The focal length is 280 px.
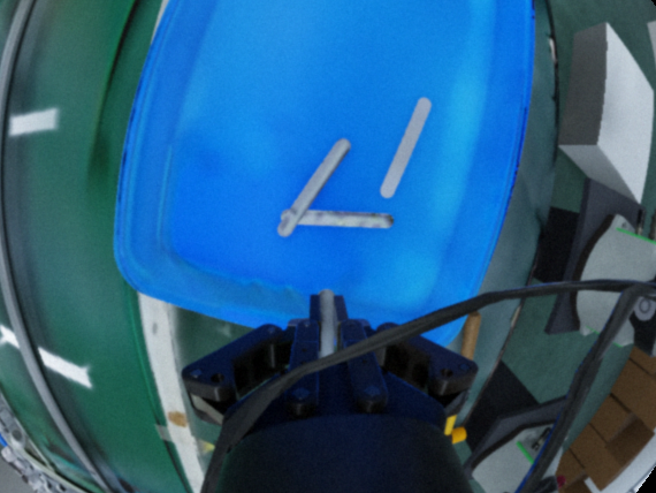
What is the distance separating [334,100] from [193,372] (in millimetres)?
223

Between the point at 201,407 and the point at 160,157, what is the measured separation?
8.22 inches

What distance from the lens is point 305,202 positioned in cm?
23.9

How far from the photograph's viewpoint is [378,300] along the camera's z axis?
0.901ft

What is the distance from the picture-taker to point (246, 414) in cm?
7.9

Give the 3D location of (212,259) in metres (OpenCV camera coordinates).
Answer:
(-0.109, 0.013, 0.252)

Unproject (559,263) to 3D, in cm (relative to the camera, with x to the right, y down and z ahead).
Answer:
(38.2, 3.1, 35.8)

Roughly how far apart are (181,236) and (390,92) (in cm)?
23.4

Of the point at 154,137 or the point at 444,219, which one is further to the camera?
the point at 444,219

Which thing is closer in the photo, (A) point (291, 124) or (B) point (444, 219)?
(A) point (291, 124)

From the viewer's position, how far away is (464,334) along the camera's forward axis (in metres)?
0.29

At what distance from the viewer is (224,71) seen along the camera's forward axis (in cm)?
20.6

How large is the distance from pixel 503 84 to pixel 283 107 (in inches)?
8.34

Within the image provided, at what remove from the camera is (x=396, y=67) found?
0.705ft

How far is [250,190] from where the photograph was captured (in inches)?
9.35

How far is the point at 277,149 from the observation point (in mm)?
229
